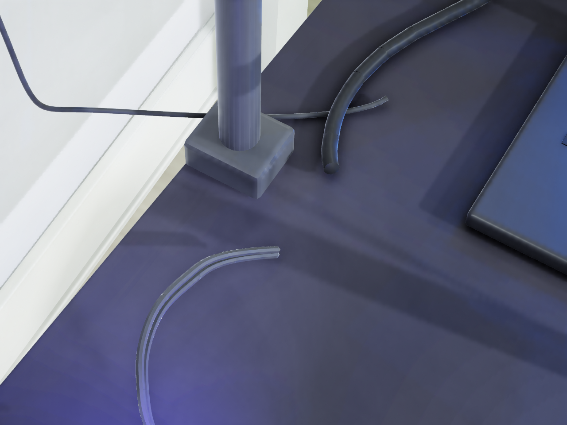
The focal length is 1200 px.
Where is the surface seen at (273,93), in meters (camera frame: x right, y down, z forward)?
(-0.008, -0.100, 1.014)

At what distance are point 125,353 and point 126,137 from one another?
2.826 ft

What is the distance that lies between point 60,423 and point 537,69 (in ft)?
1.649

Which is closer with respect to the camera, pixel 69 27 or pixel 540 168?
pixel 540 168

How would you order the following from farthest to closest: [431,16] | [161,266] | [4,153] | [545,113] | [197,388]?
[4,153] → [431,16] → [545,113] → [161,266] → [197,388]

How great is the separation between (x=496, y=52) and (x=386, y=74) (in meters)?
0.101

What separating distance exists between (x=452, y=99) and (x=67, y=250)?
2.619 feet

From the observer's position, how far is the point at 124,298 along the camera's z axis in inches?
35.46

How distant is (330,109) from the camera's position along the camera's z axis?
99.3cm

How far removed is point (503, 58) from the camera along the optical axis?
1.044 m

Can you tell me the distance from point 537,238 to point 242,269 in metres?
0.226

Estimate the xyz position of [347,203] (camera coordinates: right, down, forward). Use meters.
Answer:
(0.051, -0.007, 0.954)

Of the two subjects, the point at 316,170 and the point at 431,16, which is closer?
the point at 316,170

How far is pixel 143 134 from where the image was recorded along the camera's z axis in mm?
1740

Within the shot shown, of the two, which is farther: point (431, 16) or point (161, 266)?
point (431, 16)

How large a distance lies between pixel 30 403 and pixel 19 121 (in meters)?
0.632

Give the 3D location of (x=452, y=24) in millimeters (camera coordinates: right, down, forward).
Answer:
(150, -167, 1064)

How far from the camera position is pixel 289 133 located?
0.956 m

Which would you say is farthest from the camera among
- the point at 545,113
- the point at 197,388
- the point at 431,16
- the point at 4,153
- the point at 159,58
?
the point at 159,58

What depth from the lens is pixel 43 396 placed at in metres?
0.855

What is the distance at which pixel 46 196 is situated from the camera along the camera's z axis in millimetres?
1578

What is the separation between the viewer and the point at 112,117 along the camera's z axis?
1666mm

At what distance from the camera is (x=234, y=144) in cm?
93.8
